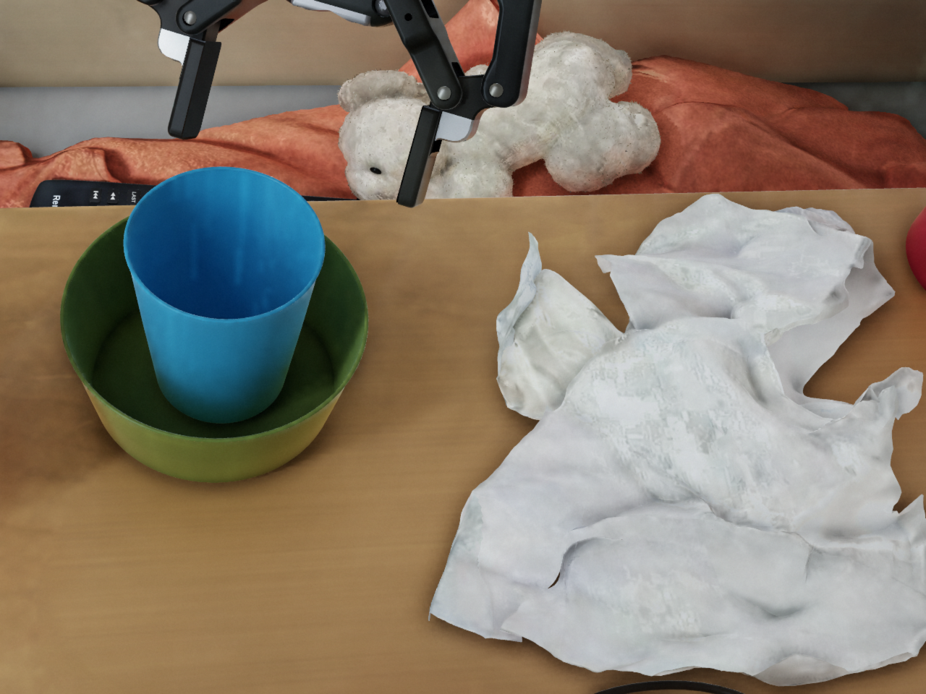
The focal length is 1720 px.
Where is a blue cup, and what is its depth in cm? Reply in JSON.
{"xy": [215, 334], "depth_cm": 63.1}
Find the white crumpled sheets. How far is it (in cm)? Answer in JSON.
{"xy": [718, 388], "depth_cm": 69.0}
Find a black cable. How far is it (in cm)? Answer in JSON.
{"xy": [656, 685], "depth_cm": 64.9}
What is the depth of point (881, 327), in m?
0.78
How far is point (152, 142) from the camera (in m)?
1.05
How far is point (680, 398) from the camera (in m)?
0.69
